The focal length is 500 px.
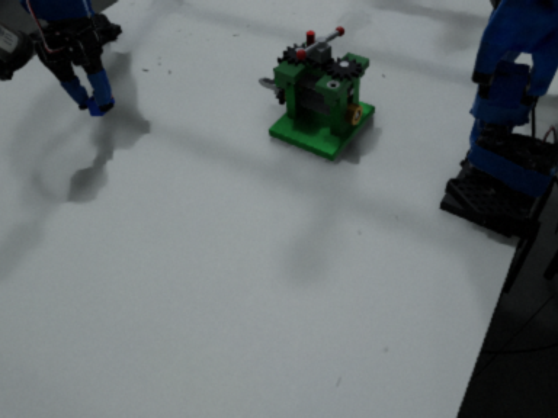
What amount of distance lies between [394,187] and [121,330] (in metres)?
0.33

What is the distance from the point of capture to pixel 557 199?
1.48 meters

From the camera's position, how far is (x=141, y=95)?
2.376 ft

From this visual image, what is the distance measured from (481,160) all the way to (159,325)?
1.184 feet

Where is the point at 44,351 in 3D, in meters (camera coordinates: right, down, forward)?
(-0.218, 0.133, 0.472)

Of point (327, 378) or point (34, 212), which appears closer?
point (327, 378)

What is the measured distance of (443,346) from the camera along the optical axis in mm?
443

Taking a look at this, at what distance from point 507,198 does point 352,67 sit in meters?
0.22

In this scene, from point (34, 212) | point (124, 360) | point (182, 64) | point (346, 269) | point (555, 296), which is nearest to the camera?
point (124, 360)

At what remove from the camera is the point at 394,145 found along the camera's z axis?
0.61m

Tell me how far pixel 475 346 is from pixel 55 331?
1.282ft

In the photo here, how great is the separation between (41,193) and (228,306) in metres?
0.29

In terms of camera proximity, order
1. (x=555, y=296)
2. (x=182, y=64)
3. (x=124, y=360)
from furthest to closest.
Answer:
(x=555, y=296), (x=182, y=64), (x=124, y=360)

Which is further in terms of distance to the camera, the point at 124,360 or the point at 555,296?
the point at 555,296

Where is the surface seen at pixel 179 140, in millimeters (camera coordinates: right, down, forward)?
(-129, -90, 654)

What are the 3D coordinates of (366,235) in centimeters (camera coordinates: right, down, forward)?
(9.3, 2.8, 52.9)

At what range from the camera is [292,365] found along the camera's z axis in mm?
444

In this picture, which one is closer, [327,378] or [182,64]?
[327,378]

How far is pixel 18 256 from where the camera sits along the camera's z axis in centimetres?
54.9

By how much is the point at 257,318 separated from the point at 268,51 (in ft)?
1.50

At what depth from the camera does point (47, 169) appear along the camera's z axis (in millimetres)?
637

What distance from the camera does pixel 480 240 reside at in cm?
51.4

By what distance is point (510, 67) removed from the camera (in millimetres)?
473
